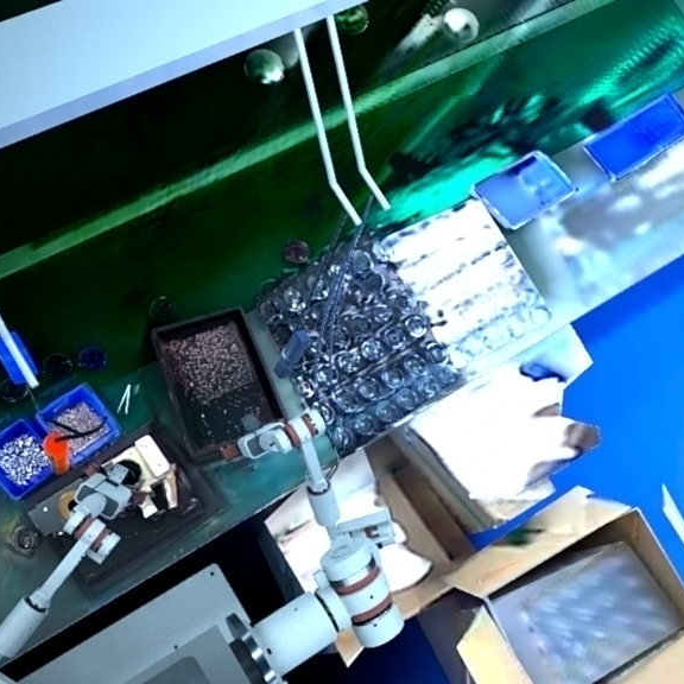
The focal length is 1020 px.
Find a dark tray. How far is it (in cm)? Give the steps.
Location: (271, 404)
Edge pixels: (170, 394), (265, 363)
Size in pixels = sqrt((265 - 170)^2 + (394 - 363)^2) = 100 px
True size ≈ 22.8 cm
Distance from the camera = focal length * true size / size in pixels = 1020 * 22.8 / 100 = 232.6 cm
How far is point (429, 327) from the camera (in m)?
2.562
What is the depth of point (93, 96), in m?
1.163
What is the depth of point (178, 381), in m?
2.358
